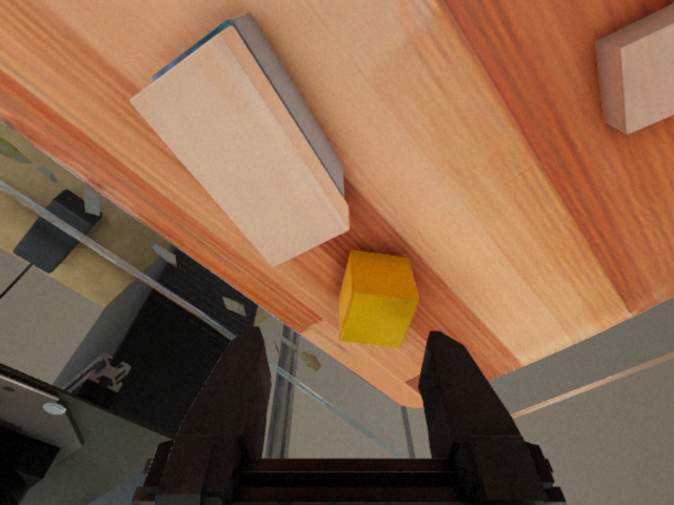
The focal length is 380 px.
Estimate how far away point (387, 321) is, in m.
0.158
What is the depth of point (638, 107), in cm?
12.2
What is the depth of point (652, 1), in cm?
11.8
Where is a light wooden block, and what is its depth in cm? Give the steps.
Location: (253, 184)
Edges: (180, 61), (302, 252)
Span in pixels = sqrt((302 - 180)^2 + (252 - 61)^2) = 227 px
True span: about 5.9 cm
Depth = focal length * true span / span in pixels = 380 * 5.9 / 227 = 9.9 cm
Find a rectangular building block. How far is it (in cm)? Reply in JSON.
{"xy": [315, 140], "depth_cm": 12.3}
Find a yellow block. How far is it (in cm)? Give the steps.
Location: (390, 285)
Edges: (373, 344), (385, 254)
Span in pixels = sqrt((385 - 373)^2 + (344 - 254)^2) = 91 px
True span: about 4.0 cm
Depth = focal length * true span / span in pixels = 380 * 4.0 / 91 = 16.7 cm
